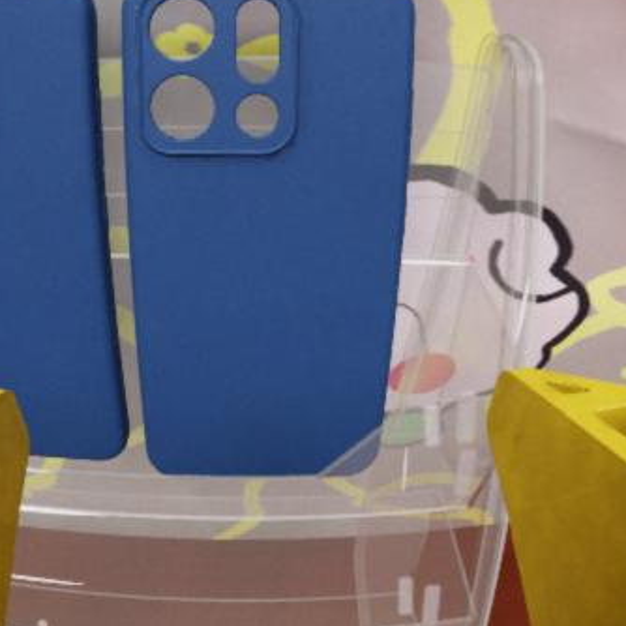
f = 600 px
Which has the lower depth value, the spot at pixel column 246, row 433 or the dark blue phone case at column 250, row 238?
Answer: The dark blue phone case at column 250, row 238 is closer to the camera.
please estimate depth for the spot at pixel column 216, row 454
Roughly is fine.
Answer: Roughly 18 cm.
From the spot at pixel column 274, row 430, how far is the dark blue phone case at column 250, row 238? Roughly is fine.
Answer: Straight line: 6 cm.
Hey, which is nearer the camera, the spot at pixel column 274, row 430 or the spot at pixel column 223, row 165?
Answer: The spot at pixel column 223, row 165 is closest.
How far into the scene is the spot at pixel column 306, row 267, counting from the camera? Roughly is fine.
Answer: 16 cm or so.
Is the camera more than 30 cm away from the spot at pixel column 98, row 128? (yes/no)
Answer: no
Camera-to-spot at pixel column 375, row 59 range? Roughly is fine.
Answer: 14 cm from the camera.
Determine the distance from the spot at pixel column 223, row 165 to the spot at pixel column 98, row 128. Roughly is fine.
Answer: Close to 3 cm.
